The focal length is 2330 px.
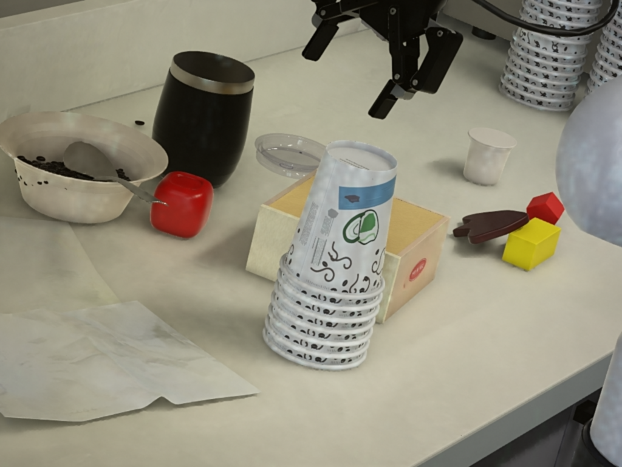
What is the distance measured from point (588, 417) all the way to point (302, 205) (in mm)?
328

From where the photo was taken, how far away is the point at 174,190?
2.027 meters

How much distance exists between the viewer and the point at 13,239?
6.418ft

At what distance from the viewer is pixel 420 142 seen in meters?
2.401

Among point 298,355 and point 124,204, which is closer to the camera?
point 298,355

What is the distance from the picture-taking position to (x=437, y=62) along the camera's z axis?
200.9 cm

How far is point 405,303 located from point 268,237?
13.4cm

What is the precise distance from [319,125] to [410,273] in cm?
41.5

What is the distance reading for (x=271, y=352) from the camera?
187.6 centimetres

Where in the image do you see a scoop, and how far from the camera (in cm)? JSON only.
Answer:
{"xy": [88, 155], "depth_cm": 207.1}

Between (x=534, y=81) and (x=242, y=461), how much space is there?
3.213ft

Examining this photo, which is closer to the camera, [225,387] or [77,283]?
[225,387]

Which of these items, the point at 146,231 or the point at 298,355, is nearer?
the point at 298,355

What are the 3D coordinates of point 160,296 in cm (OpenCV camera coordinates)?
(-12.4, 5.2, 192.6)

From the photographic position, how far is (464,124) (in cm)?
248.3

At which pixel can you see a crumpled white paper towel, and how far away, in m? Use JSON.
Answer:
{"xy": [143, 357], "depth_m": 1.810}

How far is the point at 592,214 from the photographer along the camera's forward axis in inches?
55.82

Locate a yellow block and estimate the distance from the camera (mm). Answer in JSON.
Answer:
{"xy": [517, 252], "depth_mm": 2149}

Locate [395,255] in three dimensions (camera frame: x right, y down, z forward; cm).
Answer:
(7.1, 1.8, 195.3)

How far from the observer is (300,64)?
100.01 inches
